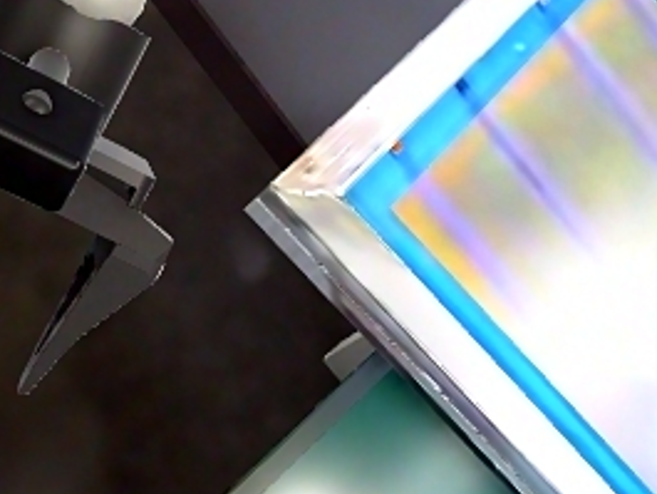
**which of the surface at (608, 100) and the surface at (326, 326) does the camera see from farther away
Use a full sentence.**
Checking the surface at (608, 100) against the surface at (326, 326), the farther from the camera turns out to be the surface at (326, 326).

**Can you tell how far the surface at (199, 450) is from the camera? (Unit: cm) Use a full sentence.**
The surface at (199, 450) sits 155.8 centimeters from the camera.

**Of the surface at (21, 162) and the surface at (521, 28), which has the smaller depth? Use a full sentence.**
Comparing how far the surface at (21, 162) and the surface at (521, 28) are from the camera, the nearer is the surface at (21, 162).

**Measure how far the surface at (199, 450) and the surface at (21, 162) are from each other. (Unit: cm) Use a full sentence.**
The real-world distance between the surface at (199, 450) and the surface at (21, 162) is approximately 115.1 centimeters.

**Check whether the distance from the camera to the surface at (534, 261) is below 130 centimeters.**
yes

